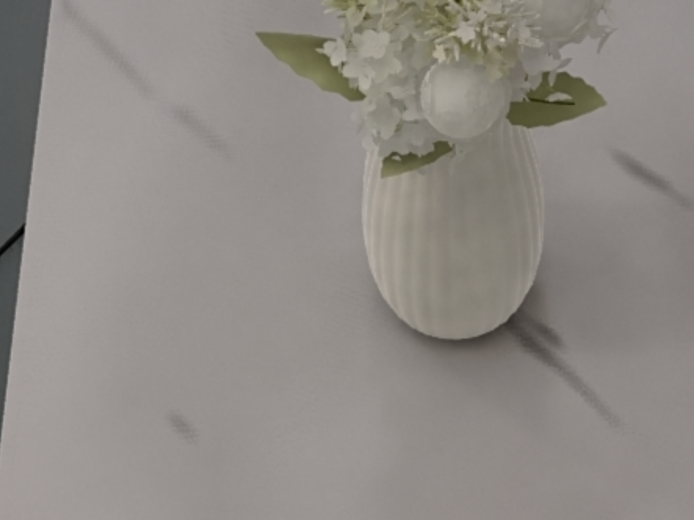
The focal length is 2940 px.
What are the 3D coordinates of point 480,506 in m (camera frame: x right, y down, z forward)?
(0.069, 0.128, 1.535)

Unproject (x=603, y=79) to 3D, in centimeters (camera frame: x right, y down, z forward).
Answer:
(14.3, -10.1, 165.0)

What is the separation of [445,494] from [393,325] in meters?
0.102

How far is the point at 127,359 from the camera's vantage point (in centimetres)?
158.2

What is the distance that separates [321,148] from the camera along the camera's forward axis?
163.7 centimetres

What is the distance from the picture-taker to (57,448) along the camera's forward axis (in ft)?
5.116

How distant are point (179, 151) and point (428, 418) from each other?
0.215 metres

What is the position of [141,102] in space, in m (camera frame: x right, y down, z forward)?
(-0.116, -0.089, 1.656)

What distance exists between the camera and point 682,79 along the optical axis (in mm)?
1648

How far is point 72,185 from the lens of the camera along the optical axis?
5.357 feet

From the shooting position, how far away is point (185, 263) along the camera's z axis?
5.273 ft

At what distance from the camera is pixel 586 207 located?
161.3 centimetres

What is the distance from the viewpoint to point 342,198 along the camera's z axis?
1.622 metres

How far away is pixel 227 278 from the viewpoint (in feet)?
5.256
